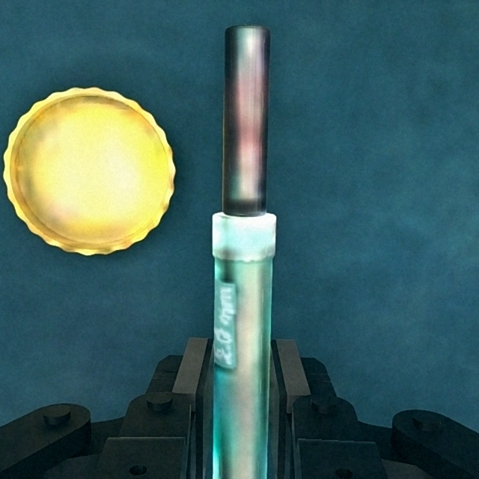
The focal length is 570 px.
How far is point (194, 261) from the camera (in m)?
0.184
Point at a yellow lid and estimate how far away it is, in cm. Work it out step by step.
Position in the image: (84, 156)
Edges: (4, 171), (174, 171)
Size in pixels = 174 − 4 = 170 px
Real size ≈ 4.8 cm
Depth = focal length × real size ÷ size in pixels = 570 × 4.8 ÷ 170 = 16.1 cm
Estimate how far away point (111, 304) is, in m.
0.183
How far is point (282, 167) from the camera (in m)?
0.183
